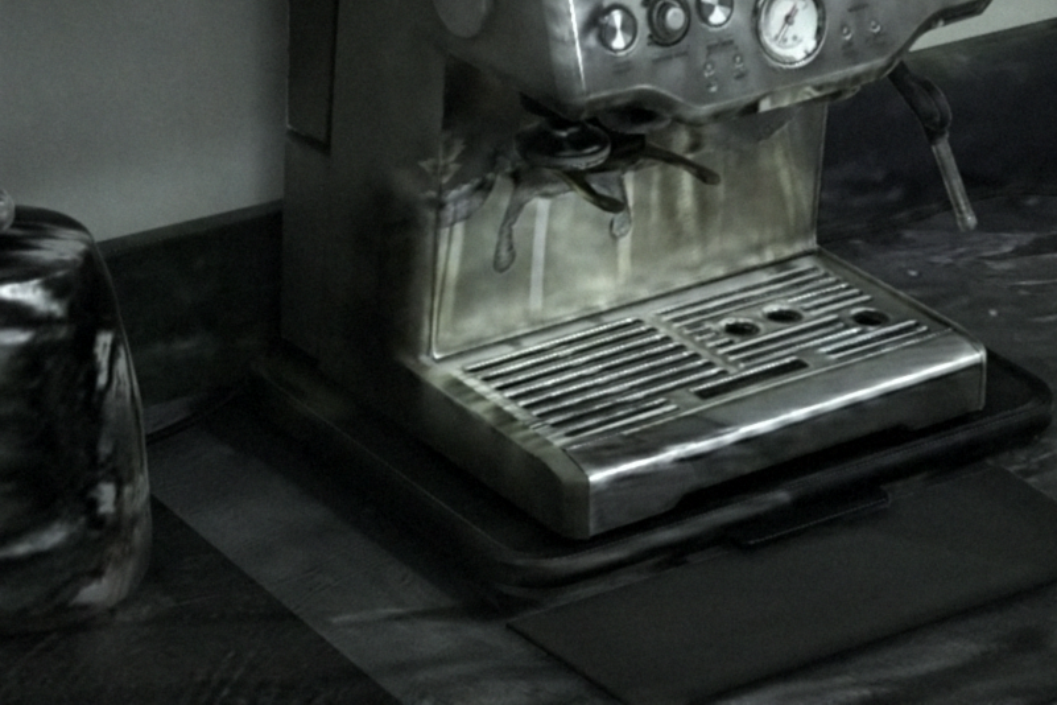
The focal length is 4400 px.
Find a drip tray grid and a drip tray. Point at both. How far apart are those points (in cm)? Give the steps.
Drip tray grid: at (810, 324), depth ≈ 248.5 cm
Drip tray: at (828, 400), depth ≈ 240.1 cm
Difference in the image plane ≈ 3.7 cm
Depth difference = 248.5 − 240.1 = 8.4 cm
Distance = √(difference in the image plane² + depth difference²) = √(3.7² + 8.4²) = 9.2 cm
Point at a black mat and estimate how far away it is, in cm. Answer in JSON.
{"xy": [673, 623], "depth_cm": 229.9}
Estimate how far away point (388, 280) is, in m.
2.42
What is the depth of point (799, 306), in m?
2.51
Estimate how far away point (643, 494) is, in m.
2.34
